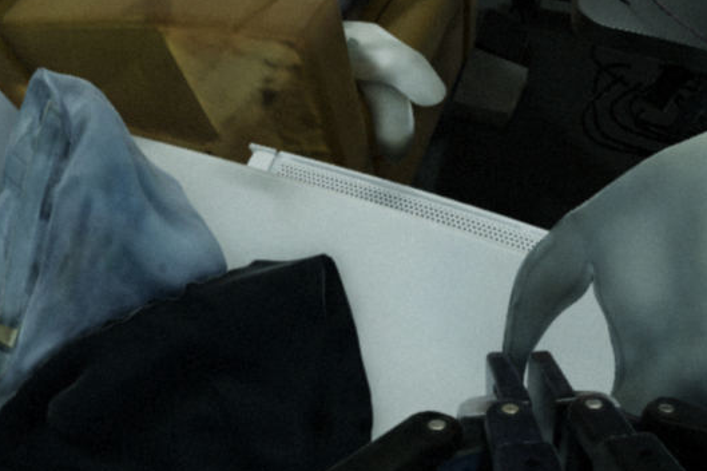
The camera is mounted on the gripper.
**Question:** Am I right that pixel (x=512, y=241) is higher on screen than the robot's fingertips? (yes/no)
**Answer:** Yes

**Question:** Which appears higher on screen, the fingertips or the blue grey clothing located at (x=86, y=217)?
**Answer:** The blue grey clothing located at (x=86, y=217)

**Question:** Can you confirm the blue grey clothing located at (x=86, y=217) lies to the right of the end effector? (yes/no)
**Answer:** No

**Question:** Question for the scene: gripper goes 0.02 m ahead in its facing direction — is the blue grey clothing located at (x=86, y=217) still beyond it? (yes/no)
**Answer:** Yes

